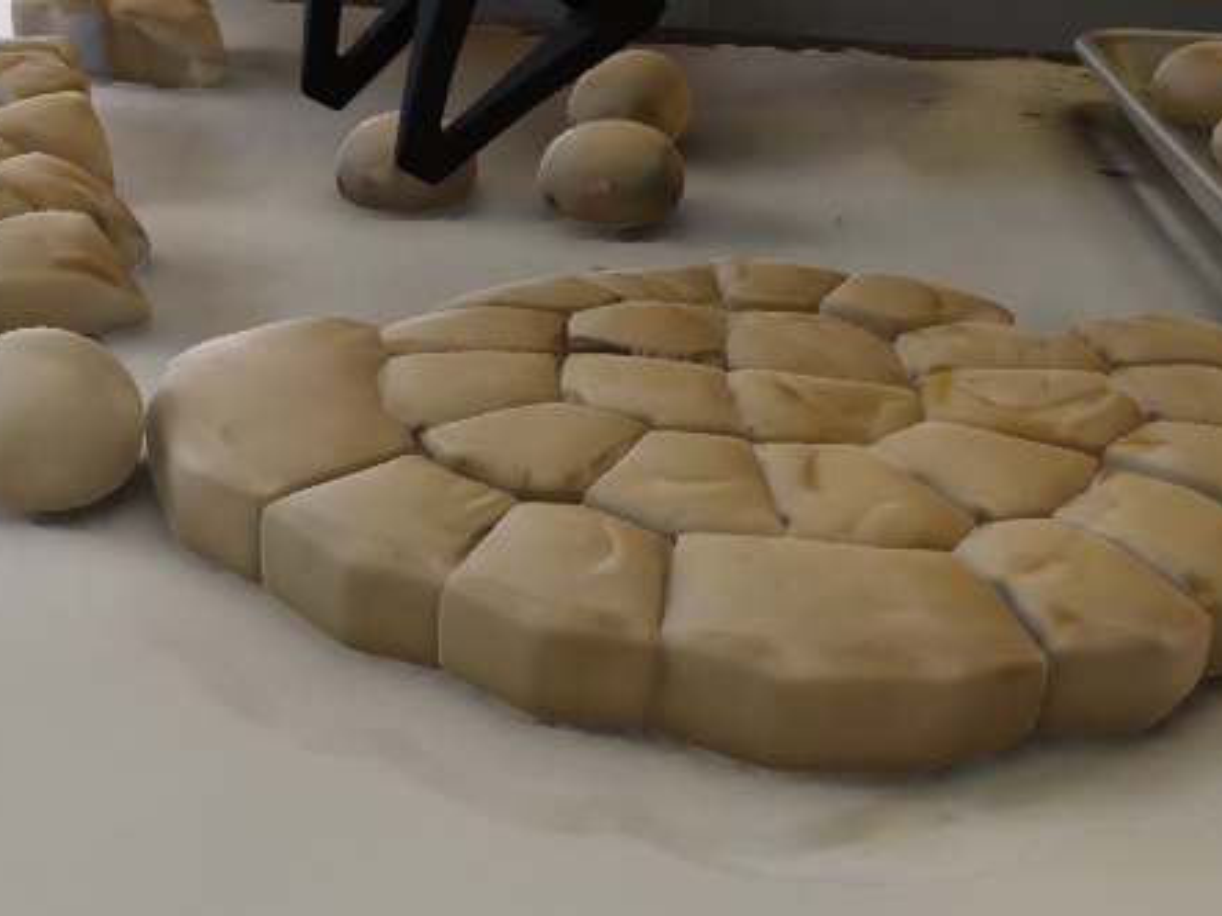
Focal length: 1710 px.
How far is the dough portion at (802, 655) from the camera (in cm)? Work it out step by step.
Physical span ≈ 8.2 cm
Endpoints: (659, 644), (1045, 676)
Apparent span = sqrt((1045 - 659)^2 + (676 - 644)^2) = 387 px
Depth = focal length * physical span / apparent span = 1710 * 8.2 / 387 = 36.2 cm
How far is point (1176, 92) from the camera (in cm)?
76.9
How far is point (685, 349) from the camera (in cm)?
47.2
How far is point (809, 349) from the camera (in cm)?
48.1
